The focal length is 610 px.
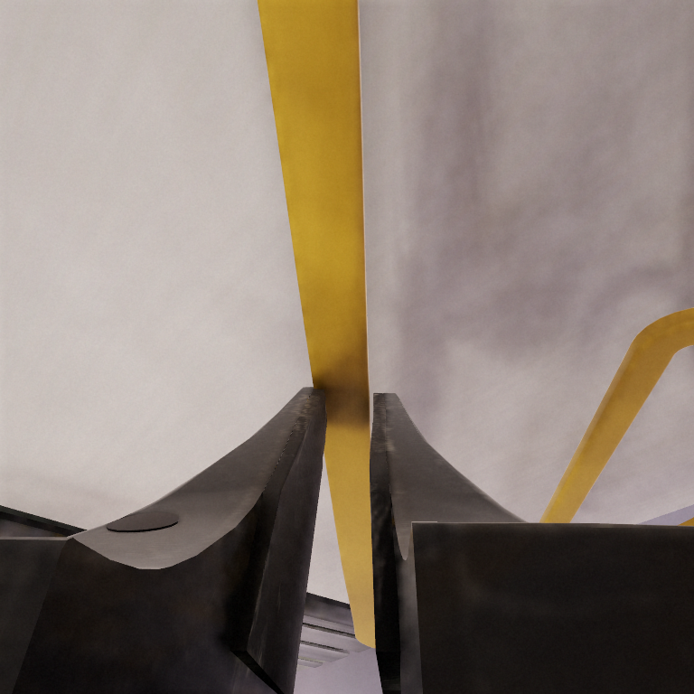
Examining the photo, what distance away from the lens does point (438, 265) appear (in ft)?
0.499

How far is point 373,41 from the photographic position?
111 mm

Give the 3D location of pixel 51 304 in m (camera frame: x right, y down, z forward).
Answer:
(-0.078, -0.011, 0.163)

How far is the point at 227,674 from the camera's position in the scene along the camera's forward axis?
0.223 ft

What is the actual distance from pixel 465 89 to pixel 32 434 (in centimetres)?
17.9

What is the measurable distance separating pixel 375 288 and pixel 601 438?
0.066 metres

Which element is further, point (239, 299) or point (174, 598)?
point (239, 299)

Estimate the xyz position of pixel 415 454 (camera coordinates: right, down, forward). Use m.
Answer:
(0.011, 0.017, 0.099)

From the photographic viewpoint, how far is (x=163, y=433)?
0.211m

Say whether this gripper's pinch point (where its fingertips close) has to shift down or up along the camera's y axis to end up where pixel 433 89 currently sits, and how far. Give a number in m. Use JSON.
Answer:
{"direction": "up", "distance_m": 0.058}

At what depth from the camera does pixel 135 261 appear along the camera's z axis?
15.1 cm

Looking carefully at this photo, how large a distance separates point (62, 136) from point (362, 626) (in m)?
0.262

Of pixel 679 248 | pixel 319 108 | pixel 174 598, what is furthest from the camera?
pixel 679 248

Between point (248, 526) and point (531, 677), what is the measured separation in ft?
0.173

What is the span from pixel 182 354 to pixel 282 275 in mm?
44

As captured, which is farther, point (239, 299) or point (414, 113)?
point (239, 299)

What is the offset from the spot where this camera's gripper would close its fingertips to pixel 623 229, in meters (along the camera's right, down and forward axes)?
(0.066, -0.036, 0.001)

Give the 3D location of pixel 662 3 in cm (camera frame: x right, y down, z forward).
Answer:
(5.4, -5.9, 10.6)

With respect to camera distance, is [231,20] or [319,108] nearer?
[319,108]

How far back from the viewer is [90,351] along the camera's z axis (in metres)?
0.178

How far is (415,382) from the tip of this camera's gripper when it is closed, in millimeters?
52

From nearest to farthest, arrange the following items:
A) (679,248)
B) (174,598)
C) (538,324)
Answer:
(174,598) < (679,248) < (538,324)

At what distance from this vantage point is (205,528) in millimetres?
69

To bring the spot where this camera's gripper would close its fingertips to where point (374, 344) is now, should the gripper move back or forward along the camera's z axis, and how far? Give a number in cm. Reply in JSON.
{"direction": "forward", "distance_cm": 3.3}

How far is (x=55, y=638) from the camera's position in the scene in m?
0.032

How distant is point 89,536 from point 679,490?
24.2 centimetres

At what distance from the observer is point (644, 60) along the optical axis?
114mm
